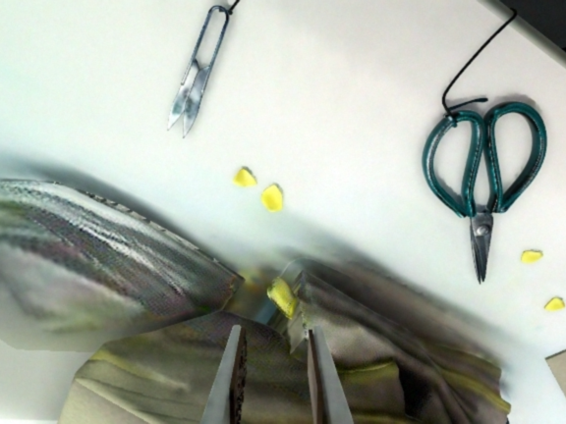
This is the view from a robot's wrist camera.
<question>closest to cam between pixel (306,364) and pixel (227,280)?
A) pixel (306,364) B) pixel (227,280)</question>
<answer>A</answer>
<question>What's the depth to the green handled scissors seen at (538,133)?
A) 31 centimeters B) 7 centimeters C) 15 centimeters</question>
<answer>A</answer>
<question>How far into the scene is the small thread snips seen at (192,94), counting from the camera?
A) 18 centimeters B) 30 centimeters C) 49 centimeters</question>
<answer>B</answer>
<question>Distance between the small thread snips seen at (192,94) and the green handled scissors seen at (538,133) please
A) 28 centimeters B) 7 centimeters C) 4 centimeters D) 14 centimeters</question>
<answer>A</answer>
